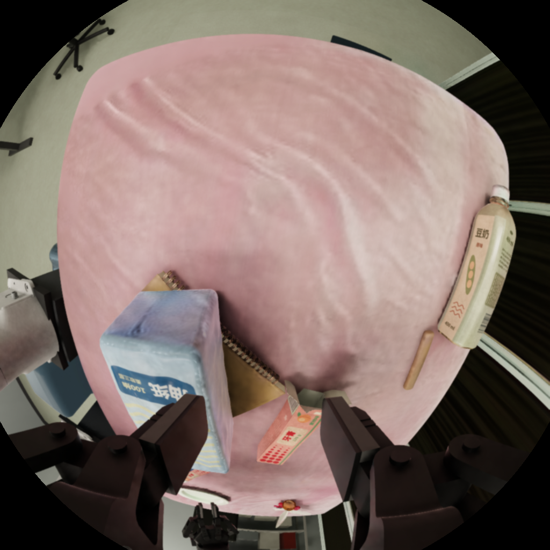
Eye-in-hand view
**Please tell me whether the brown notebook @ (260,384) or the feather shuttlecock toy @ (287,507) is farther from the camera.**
feather shuttlecock toy

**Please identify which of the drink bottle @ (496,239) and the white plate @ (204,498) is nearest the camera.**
drink bottle

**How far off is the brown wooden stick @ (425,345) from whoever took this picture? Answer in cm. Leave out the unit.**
23.2

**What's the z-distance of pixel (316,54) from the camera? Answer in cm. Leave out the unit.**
14.9

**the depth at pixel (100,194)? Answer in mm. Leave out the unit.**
190

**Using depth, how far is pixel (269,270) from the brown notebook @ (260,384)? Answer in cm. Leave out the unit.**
14.2

